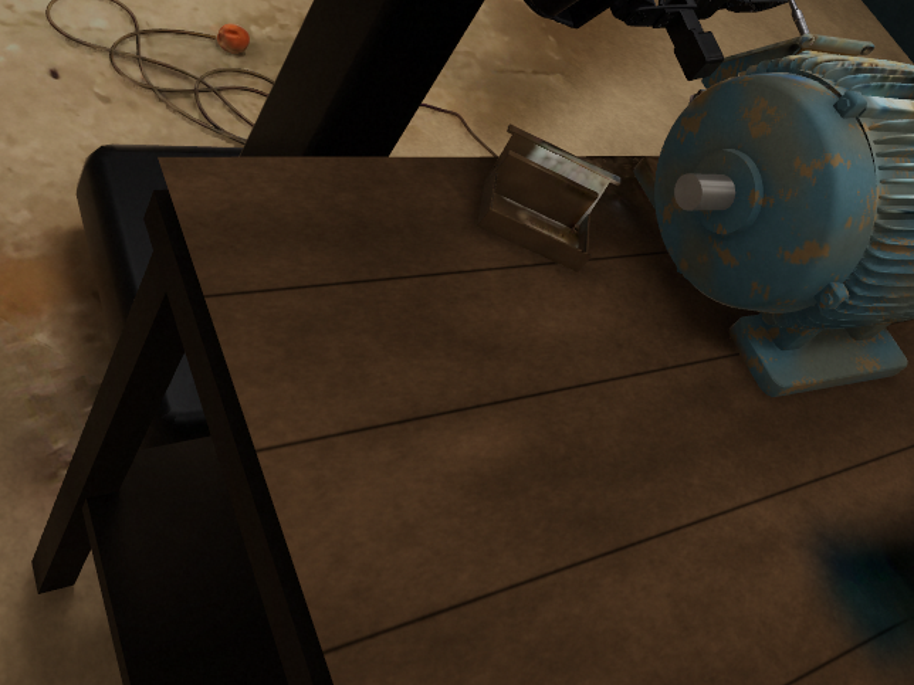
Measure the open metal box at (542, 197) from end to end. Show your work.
Physical size ≈ 13.2 cm
Opposite edges: (489, 173), (590, 219)
Apparent size = √((590 - 489)² + (219 - 173)²) = 111 px
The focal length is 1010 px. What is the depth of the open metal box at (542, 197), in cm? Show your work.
Depth = focal length × physical size / apparent size = 1010 × 13.2 / 111 = 120.1 cm
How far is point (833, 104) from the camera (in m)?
1.030
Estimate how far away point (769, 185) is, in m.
1.031
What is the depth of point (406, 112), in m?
1.545
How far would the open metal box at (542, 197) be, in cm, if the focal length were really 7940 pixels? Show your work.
Depth = focal length × physical size / apparent size = 7940 × 13.2 / 111 = 944.2 cm
